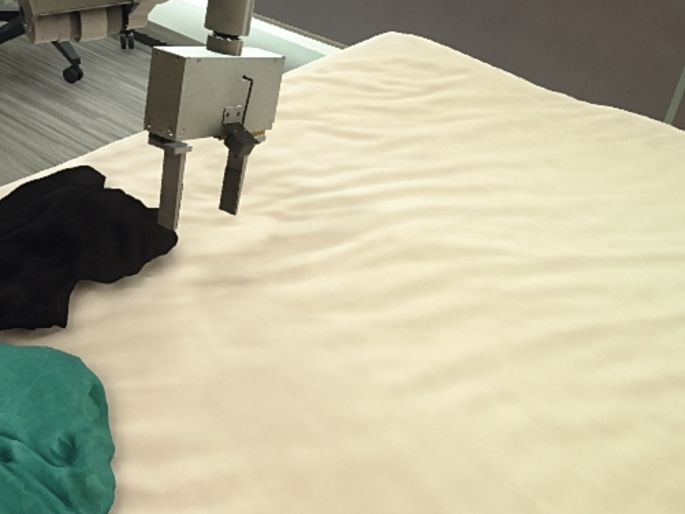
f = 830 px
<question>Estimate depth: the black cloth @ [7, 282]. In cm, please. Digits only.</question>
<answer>85.3</answer>
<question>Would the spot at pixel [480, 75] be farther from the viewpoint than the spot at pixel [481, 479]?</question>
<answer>Yes.</answer>
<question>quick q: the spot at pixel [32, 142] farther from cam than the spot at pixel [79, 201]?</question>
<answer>Yes.</answer>
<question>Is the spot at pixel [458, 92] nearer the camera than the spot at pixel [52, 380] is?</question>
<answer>No.</answer>
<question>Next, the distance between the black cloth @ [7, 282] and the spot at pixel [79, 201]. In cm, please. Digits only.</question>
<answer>15.2</answer>
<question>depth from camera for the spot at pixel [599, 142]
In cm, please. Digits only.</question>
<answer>133.2</answer>
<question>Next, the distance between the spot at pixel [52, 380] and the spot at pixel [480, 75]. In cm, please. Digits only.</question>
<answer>96.4</answer>
